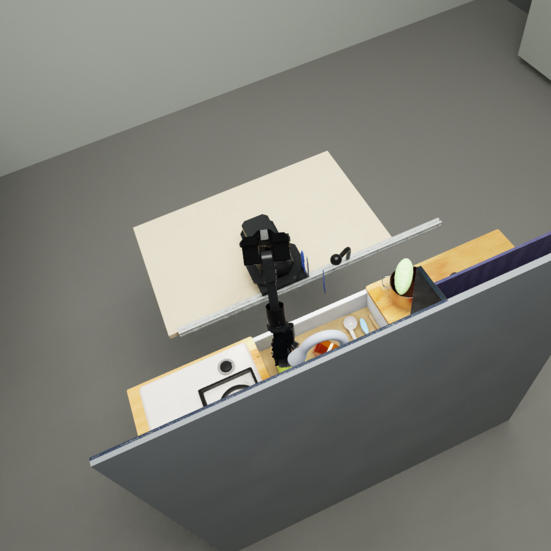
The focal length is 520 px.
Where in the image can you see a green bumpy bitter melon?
[403,272]

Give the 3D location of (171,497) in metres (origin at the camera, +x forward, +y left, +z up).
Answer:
(1.127, 0.225, -0.479)

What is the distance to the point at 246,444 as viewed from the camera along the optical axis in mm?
1070

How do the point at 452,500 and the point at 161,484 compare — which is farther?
the point at 452,500

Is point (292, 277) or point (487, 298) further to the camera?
point (292, 277)

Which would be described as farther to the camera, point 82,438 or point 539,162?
point 539,162

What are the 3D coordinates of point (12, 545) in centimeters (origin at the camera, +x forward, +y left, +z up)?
(186.4, 93.9, -96.4)

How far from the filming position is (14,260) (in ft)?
8.759

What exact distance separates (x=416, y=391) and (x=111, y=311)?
1593 millimetres

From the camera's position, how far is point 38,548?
184.7cm

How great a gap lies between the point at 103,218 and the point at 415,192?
5.286ft

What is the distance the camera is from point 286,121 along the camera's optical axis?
300.3 centimetres

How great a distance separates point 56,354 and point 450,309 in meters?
1.881

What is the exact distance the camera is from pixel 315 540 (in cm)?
173.8

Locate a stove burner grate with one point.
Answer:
(234, 376)

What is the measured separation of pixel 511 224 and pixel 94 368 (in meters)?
1.953

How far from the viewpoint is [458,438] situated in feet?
5.846

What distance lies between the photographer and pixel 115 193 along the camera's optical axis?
285.0 cm

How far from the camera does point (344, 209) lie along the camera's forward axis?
5.219 feet
